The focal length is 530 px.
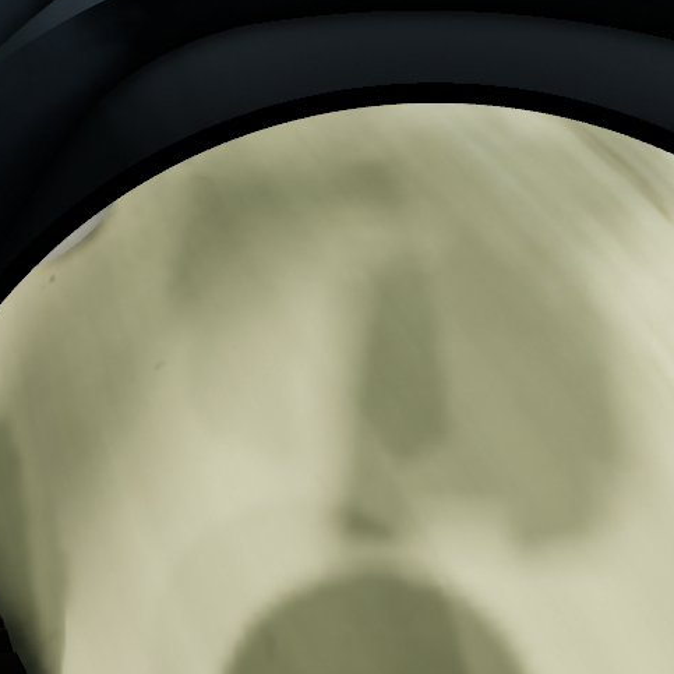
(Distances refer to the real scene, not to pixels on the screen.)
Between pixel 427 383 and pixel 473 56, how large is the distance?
0.559 feet

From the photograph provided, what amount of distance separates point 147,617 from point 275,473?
68 millimetres

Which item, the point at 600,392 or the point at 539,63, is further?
the point at 600,392

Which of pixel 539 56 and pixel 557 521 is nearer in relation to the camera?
pixel 539 56

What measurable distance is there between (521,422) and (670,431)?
0.055m

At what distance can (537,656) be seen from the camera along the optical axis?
0.128 meters

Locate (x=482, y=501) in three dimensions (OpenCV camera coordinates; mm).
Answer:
(46, 52, 157)

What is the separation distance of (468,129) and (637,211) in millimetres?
94

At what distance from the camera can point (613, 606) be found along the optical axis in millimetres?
131

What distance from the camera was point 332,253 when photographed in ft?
0.728

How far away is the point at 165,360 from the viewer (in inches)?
8.20

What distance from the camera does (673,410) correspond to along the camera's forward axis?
6.37 inches

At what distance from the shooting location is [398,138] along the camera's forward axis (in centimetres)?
25.9

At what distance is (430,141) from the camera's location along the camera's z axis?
254mm

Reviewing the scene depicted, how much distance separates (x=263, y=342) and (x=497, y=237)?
4.07 inches

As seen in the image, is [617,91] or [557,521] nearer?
[617,91]

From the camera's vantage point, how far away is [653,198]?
0.716 feet

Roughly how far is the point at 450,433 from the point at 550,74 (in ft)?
0.538

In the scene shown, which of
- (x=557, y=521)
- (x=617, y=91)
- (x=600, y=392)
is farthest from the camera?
(x=600, y=392)

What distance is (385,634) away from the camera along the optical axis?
141 mm

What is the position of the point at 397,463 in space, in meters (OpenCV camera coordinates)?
(0.019, 0.041, 0.169)

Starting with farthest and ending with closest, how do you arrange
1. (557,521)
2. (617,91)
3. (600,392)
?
(600,392) > (557,521) > (617,91)

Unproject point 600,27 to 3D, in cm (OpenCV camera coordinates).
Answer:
(1.0, -1.4, 1.8)
